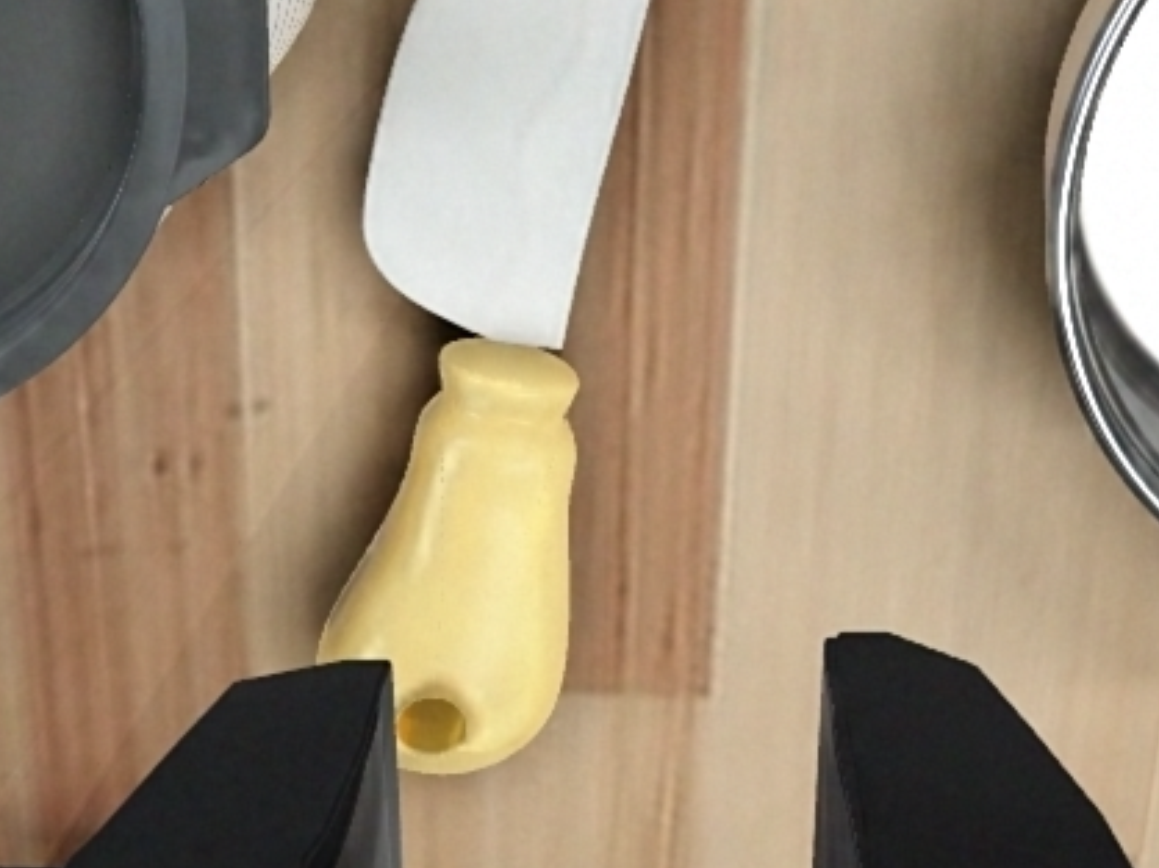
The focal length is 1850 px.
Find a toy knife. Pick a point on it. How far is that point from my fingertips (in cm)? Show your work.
Where the fingertips would meet: pixel (604, 767), depth ≈ 15.0 cm
Toy knife: pixel (461, 531), depth ≈ 21.5 cm
Forward = object depth - fingertip depth = 21.5 - 15.0 = 6.5 cm
Right of the fingertips ≈ -1.7 cm
Down from the fingertips ≈ -1.2 cm
Total distance = √(forward² + right² + down²) = √(6.5² + (-1.7)² + (-1.2)²) = 6.8 cm
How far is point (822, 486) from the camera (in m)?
0.231
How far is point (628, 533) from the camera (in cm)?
23.3
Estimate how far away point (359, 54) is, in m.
0.212
